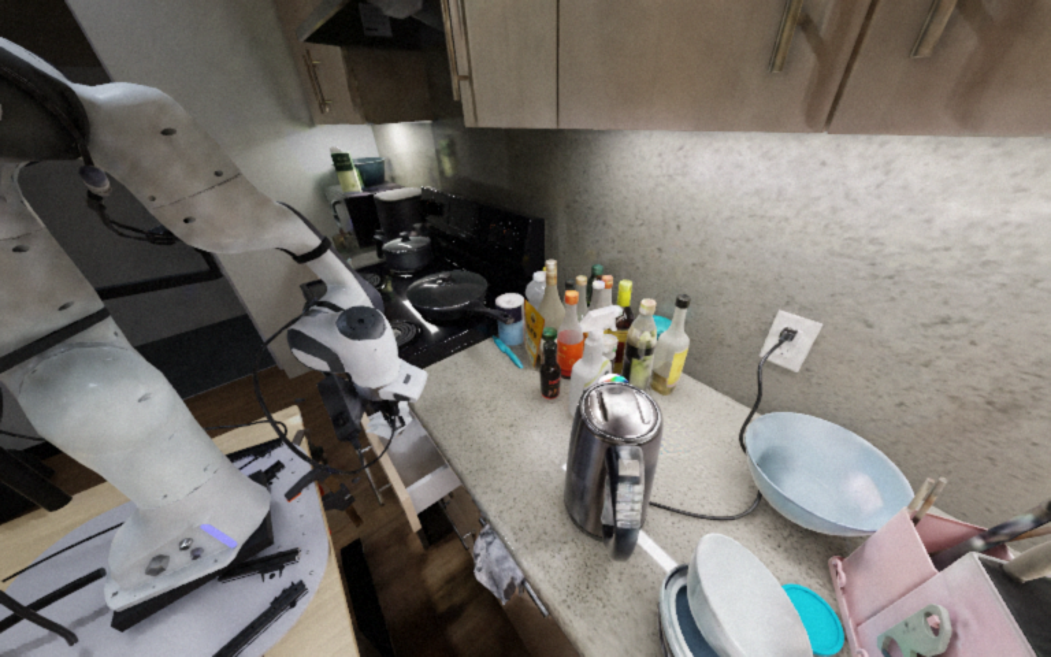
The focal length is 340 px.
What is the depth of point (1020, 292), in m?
0.437
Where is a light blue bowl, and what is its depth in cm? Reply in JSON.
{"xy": [793, 472], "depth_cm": 65.3}
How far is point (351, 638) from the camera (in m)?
0.513
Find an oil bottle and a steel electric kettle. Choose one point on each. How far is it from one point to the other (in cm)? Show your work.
Oil bottle: pixel (671, 355), depth ≈ 76.5 cm
Steel electric kettle: pixel (611, 422), depth ≈ 47.0 cm
Difference in the image plane ≈ 22.3 cm
Depth difference = 76.5 - 47.0 = 29.5 cm
Straight-line distance = sqrt(difference in the image plane^2 + depth difference^2) = sqrt(22.3^2 + 29.5^2) = 37.0 cm
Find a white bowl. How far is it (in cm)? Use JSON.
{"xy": [756, 613], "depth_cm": 43.7}
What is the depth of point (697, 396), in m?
0.833
